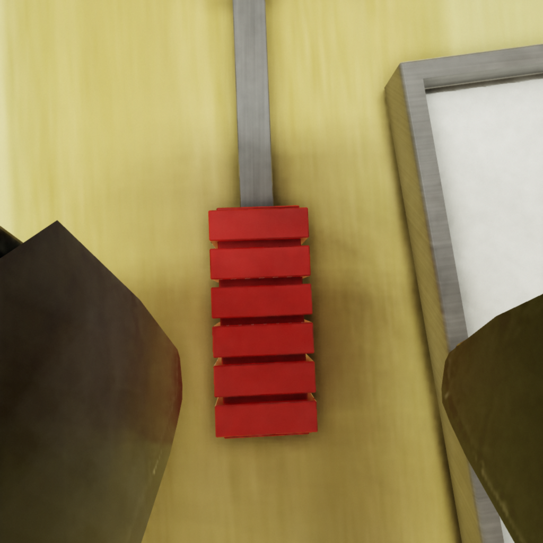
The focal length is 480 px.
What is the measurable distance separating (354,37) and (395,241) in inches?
2.59

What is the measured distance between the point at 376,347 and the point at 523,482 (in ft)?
0.272

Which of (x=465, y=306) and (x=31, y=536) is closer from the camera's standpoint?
(x=31, y=536)

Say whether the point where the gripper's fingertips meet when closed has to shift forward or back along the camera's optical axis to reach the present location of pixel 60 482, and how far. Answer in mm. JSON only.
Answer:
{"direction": "back", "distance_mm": 46}

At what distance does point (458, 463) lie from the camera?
5.31 inches

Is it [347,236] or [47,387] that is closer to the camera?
[47,387]

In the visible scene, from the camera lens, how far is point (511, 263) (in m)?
0.140

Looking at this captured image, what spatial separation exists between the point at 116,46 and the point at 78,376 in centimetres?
13.3

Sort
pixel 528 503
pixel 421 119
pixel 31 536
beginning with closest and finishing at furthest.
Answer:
pixel 31 536 → pixel 528 503 → pixel 421 119

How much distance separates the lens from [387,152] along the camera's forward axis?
0.149 m

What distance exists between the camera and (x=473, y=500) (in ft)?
0.423

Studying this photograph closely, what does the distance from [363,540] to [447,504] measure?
0.028 m

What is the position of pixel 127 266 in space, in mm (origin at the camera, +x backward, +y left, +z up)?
(-144, 44, 2)

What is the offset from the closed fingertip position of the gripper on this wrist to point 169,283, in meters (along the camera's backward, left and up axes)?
(-0.056, 0.038, 0.009)

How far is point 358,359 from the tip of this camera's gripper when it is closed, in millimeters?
62

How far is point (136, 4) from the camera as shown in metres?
0.148

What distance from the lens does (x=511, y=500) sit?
6.6 cm

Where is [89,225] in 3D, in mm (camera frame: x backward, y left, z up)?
(-144, 55, 14)

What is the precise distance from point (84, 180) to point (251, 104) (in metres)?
0.056

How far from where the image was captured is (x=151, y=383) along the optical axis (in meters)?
0.071

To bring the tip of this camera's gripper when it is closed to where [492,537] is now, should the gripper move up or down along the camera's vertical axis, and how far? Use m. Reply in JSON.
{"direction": "down", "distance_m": 0.059}

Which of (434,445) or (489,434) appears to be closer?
(489,434)

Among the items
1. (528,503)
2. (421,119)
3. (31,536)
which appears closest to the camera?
(31,536)

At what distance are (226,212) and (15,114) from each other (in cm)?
7.7

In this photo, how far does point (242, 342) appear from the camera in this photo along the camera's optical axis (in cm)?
12.2

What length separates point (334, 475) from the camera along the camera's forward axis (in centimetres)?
14.3

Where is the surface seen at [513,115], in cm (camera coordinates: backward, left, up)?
(-14.3, -7.3, 4.7)
